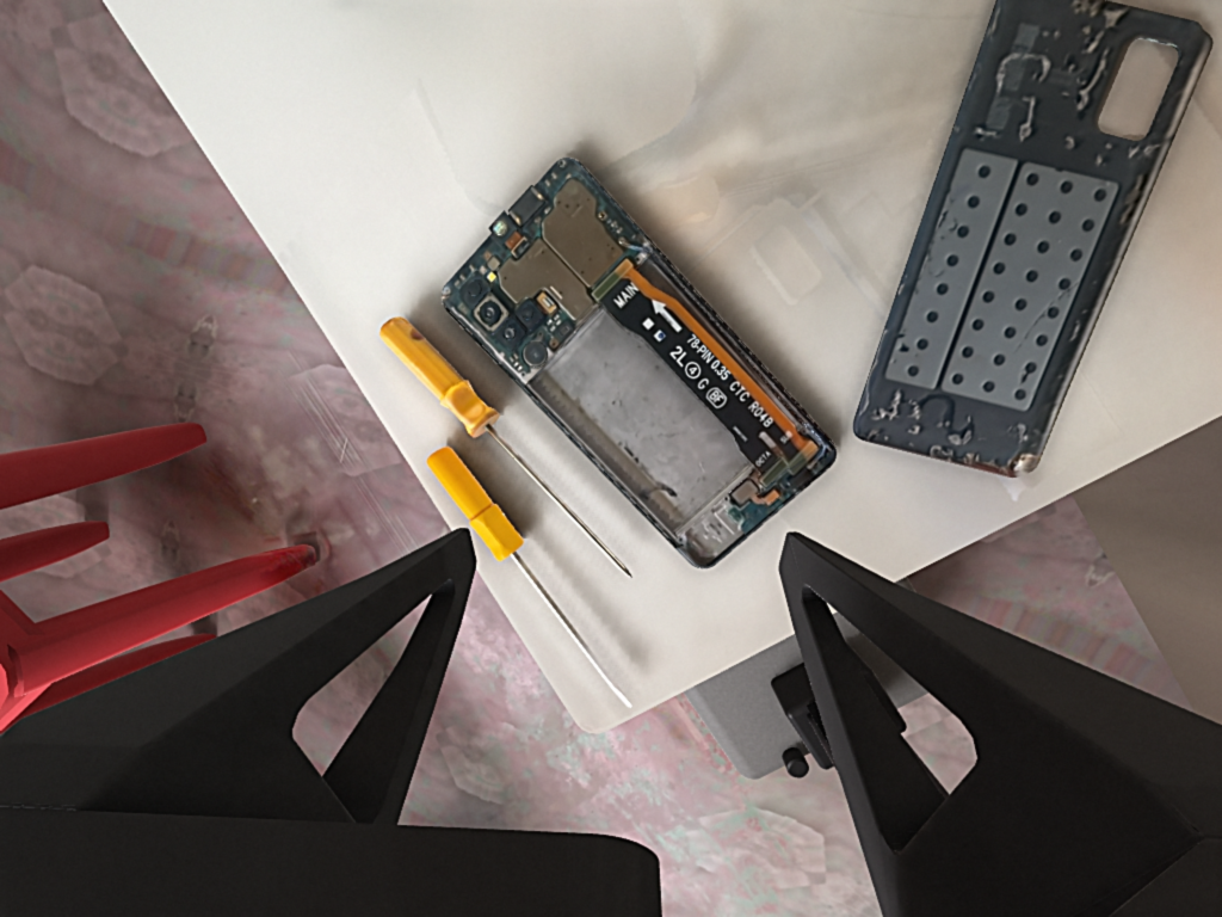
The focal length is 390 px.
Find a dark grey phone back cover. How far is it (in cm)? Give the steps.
Pixel: (1069, 195)
Edge pixels: (929, 196), (1121, 262)
Span in the image = √((1121 - 929)² + (262 - 196)²) = 203 px
Physical span ≈ 7.2 cm
Depth = focal length × physical span / span in the image = 390 × 7.2 / 203 = 13.8 cm
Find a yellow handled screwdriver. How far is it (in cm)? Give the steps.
Pixel: (475, 410)
Edge pixels: (386, 321), (631, 577)
Span in the image = √((631 - 386)² + (577 - 321)²) = 354 px
Physical span ≈ 13.7 cm
Depth = focal length × physical span / span in the image = 390 × 13.7 / 354 = 15.1 cm
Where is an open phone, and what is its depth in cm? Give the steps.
Pixel: (635, 339)
Edge pixels: (496, 218), (773, 515)
Span in the image = √((773 - 496)² + (515 - 218)²) = 406 px
Physical span ≈ 15.5 cm
Depth = focal length × physical span / span in the image = 390 × 15.5 / 406 = 14.9 cm
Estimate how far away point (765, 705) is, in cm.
74.0
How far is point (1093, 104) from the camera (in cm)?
13.7
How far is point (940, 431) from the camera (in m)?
0.15
